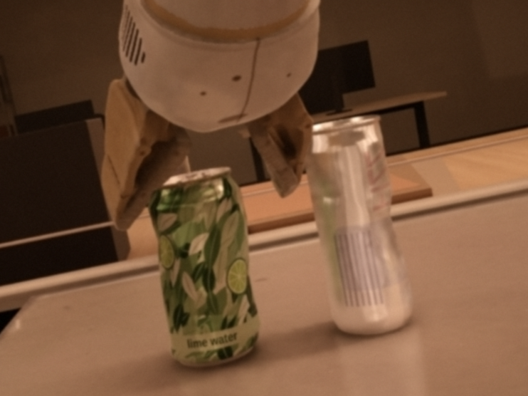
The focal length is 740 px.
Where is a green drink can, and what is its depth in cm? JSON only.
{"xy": [201, 233], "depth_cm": 46.0}
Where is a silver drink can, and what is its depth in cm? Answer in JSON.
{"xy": [381, 305], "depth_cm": 47.3}
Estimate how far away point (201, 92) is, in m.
0.332
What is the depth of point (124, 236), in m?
1.595
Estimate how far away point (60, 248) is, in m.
1.423
